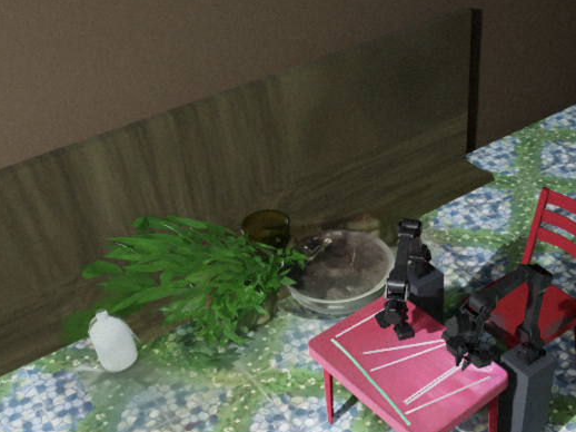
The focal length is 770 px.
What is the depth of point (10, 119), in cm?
295.1
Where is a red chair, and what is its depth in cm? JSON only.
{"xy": [550, 325], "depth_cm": 309.1}
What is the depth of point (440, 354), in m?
2.78
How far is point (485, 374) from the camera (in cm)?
270.7
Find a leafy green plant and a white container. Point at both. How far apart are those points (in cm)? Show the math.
Leafy green plant: at (221, 276), depth ≈ 321.4 cm
White container: at (105, 333), depth ≈ 332.8 cm
Gap across the image ≈ 58.0 cm
Depth gap = 332.8 - 321.4 = 11.4 cm
Distance = sqrt(gap across the image^2 + depth gap^2) = sqrt(58.0^2 + 11.4^2) = 59.1 cm
